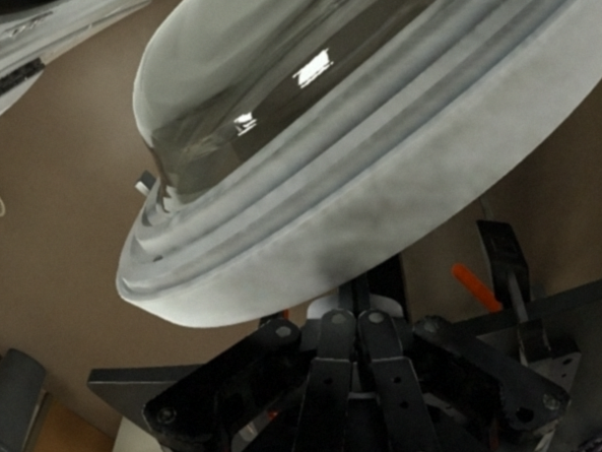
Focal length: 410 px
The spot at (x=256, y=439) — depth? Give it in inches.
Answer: I'd estimate 4.0 in.
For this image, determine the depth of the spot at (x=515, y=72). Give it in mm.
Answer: The camera is 94 mm from the spot at (x=515, y=72).
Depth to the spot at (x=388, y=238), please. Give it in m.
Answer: It's roughly 0.129 m from the lens.
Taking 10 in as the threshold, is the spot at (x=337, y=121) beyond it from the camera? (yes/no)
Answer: No.
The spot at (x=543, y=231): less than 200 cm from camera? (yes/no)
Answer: Yes.
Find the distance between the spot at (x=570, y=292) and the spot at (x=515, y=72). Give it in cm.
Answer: approx 22.4 cm
